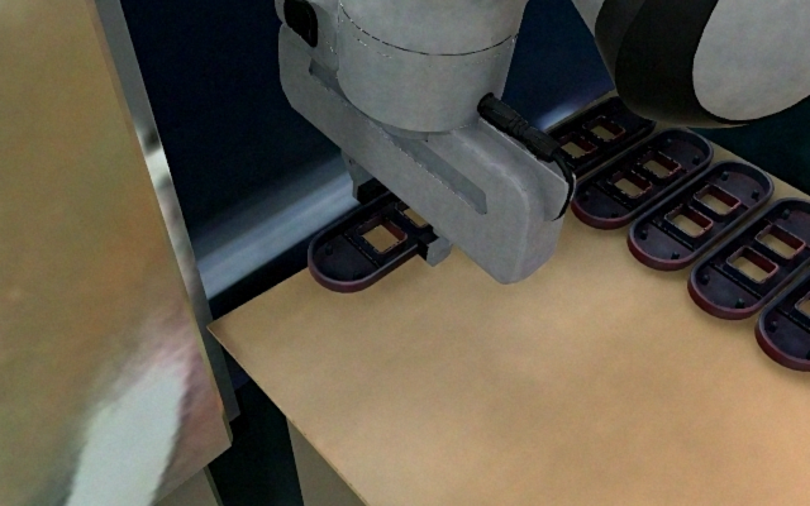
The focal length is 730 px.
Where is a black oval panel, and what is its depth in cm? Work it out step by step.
Pixel: (732, 295)
Edge pixels: (735, 231), (782, 289)
Size in the image = sqrt((782 - 735)**2 + (289 - 231)**2) = 75 px
True size ~ 5.2 cm
Depth = focal length * true size / size in the image = 730 * 5.2 / 75 = 50.6 cm
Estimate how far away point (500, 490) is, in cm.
38.8
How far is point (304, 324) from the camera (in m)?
0.460
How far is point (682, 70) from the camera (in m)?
0.252
